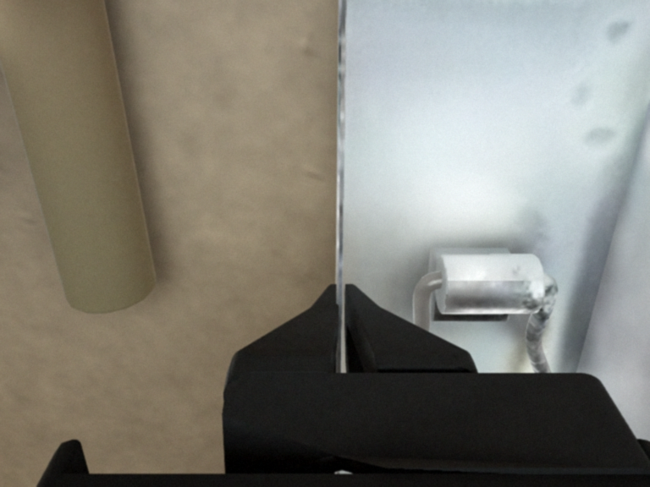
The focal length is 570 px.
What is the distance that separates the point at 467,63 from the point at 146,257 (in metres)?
0.13

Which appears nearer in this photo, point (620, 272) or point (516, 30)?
point (516, 30)

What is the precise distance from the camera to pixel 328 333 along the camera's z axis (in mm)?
125

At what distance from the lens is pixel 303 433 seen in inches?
3.84

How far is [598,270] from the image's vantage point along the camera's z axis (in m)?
0.21

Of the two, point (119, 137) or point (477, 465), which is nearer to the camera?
point (477, 465)

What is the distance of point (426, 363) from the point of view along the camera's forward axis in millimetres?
108

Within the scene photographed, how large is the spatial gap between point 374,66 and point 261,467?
0.397ft

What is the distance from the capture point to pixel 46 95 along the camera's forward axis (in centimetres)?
17.3

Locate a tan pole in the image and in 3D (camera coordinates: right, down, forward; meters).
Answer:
[57,37], at (-0.078, -0.060, 0.167)

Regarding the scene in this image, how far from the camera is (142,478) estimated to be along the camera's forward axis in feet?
0.28

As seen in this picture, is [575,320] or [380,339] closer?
[380,339]

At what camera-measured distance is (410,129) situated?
183mm

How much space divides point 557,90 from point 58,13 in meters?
0.15

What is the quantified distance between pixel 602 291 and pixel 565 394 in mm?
123

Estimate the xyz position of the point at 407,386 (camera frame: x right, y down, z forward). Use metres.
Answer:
(0.015, 0.026, 0.104)

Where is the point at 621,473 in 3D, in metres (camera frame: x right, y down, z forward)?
(0.045, 0.035, 0.087)

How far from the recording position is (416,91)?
0.583ft
